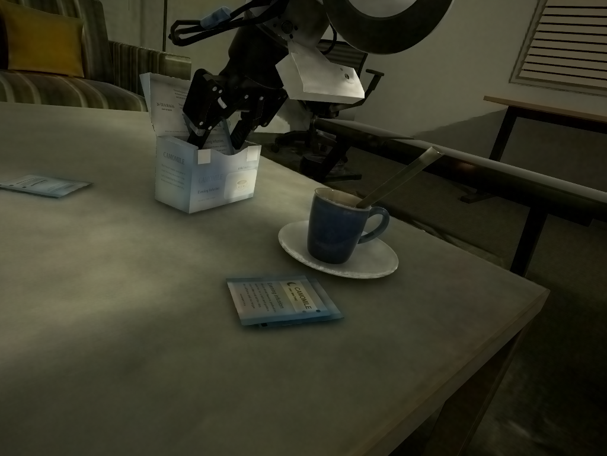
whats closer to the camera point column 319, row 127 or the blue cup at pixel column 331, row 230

The blue cup at pixel column 331, row 230

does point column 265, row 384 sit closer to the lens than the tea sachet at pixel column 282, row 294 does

Yep

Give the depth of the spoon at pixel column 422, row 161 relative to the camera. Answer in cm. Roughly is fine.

~32 cm

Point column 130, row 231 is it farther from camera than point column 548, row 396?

Nope

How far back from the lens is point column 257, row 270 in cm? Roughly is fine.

~37 cm

